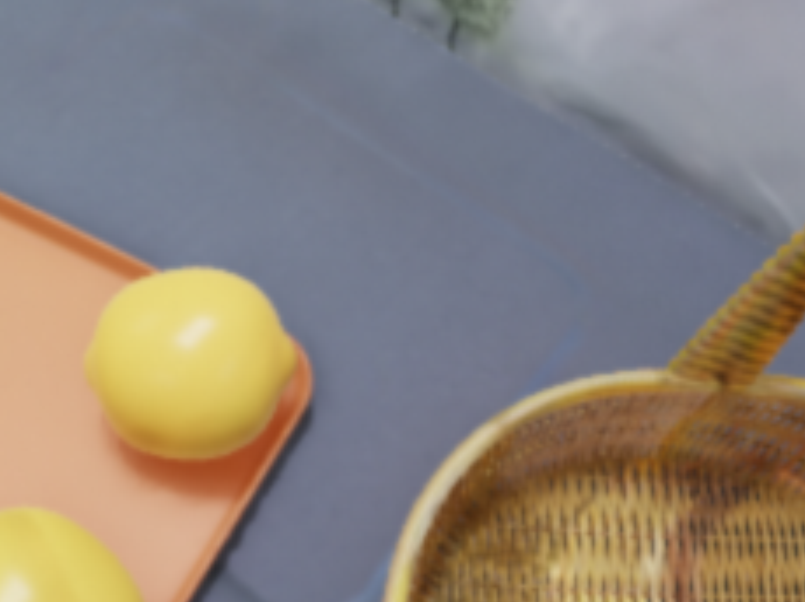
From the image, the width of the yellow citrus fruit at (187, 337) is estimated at 3.0 inches.
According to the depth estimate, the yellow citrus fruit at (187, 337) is 13.0 inches from the camera.
